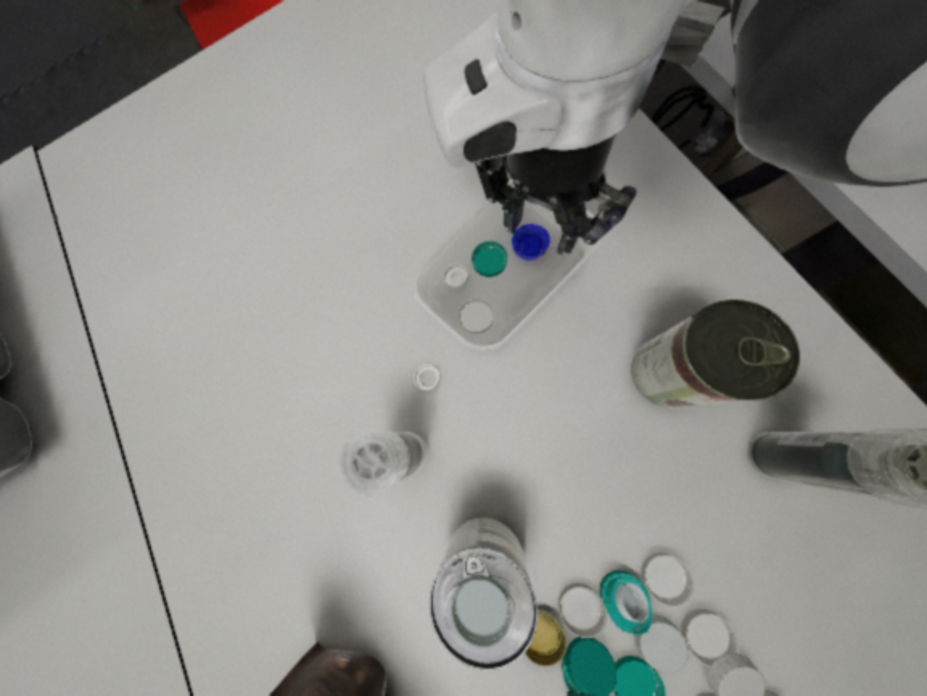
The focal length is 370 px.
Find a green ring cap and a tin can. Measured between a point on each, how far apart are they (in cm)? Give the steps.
Green ring cap: pixel (609, 604), depth ~ 30.9 cm
Tin can: pixel (744, 347), depth ~ 27.0 cm
Gap in the image plane ~ 23.2 cm
Depth gap = 30.9 - 27.0 = 3.9 cm
Total distance = sqrt(gap in the image plane**2 + depth gap**2) = sqrt(23.2**2 + 3.9**2) = 23.5 cm
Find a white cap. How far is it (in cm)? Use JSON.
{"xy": [580, 613], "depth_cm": 33.5}
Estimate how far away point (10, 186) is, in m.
0.572
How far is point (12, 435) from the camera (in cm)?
44.1
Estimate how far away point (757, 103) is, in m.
0.118
